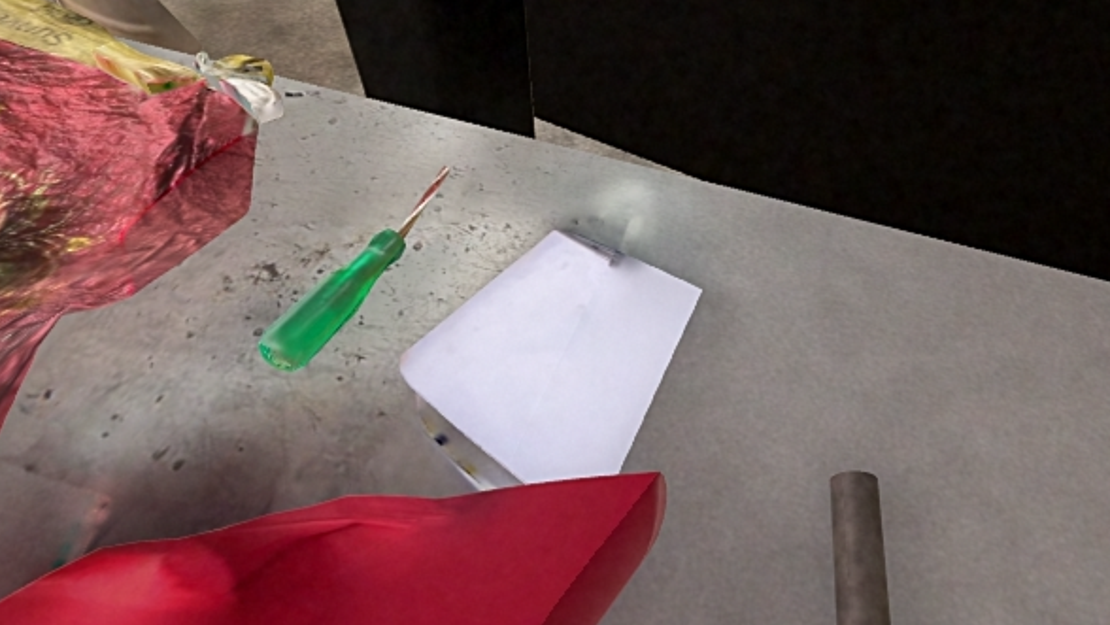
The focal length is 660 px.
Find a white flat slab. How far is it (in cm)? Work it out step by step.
Location: (525, 346)
Endpoints: (453, 313), (651, 403)
Size in the image = sqrt((651 - 453)^2 + (403 - 313)^2) = 217 px
True size ≈ 11.6 cm
Distance = focal length * true size / size in the image = 660 * 11.6 / 217 = 35.3 cm
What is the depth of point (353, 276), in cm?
35.0
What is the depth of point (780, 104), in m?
1.556
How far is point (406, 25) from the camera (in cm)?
72.2
